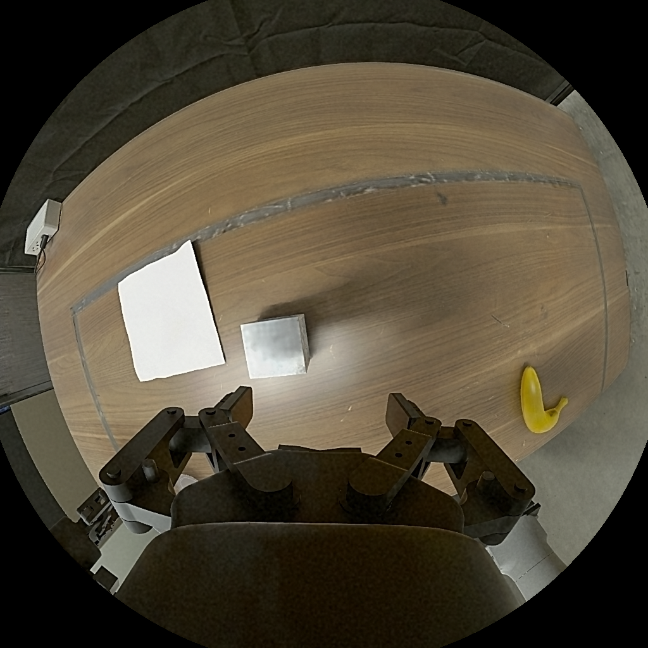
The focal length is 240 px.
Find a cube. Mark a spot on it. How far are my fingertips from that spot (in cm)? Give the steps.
Where the fingertips would meet: at (320, 401), depth ≈ 14.7 cm
Cube: at (274, 342), depth ≈ 20.6 cm
Forward = object depth - fingertip depth = 20.6 - 14.7 = 5.9 cm
Right of the fingertips ≈ -4.1 cm
Down from the fingertips ≈ -3.4 cm
Straight-line distance = √(forward² + right² + down²) = √(5.9² + (-4.1)² + (-3.4)²) = 7.9 cm
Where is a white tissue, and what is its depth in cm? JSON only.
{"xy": [152, 302], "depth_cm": 25.2}
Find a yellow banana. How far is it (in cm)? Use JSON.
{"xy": [536, 409], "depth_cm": 22.7}
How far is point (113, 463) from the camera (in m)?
0.04
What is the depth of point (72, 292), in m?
0.26
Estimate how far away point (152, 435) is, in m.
0.07
